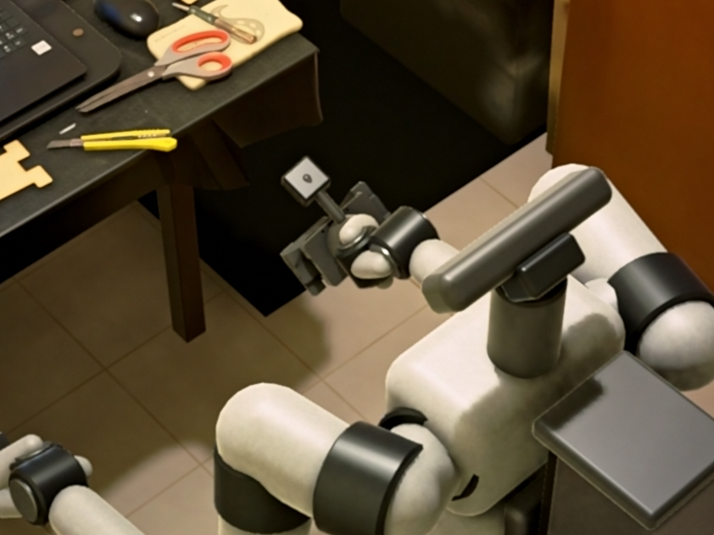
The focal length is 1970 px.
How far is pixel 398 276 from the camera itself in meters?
2.159

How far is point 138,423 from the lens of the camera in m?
3.064

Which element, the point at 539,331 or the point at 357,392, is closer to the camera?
the point at 539,331

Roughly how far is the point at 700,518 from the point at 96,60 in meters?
1.201

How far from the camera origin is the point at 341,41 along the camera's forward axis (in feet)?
11.907

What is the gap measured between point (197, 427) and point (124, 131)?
74.1 cm

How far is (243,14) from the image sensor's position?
257.5cm

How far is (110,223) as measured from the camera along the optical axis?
334.1cm

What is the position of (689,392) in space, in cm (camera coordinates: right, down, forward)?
(52.3, 19.7, 310.1)

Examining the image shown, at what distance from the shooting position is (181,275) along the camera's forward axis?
119.82 inches

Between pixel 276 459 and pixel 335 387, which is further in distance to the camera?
pixel 335 387

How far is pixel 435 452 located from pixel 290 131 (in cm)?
194.8

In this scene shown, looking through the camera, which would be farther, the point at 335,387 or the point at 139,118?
the point at 335,387

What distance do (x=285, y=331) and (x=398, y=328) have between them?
0.598ft

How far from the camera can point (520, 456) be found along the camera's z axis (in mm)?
1622

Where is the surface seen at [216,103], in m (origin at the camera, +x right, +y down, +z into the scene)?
(-0.177, -0.207, 2.481)

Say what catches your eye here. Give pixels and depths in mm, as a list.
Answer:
- black mouse (142, 13): 2544 mm
- beige cloth pouch (253, 4): 2586 mm
- yellow utility knife (144, 138): 2431 mm

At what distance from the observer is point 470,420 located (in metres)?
1.565
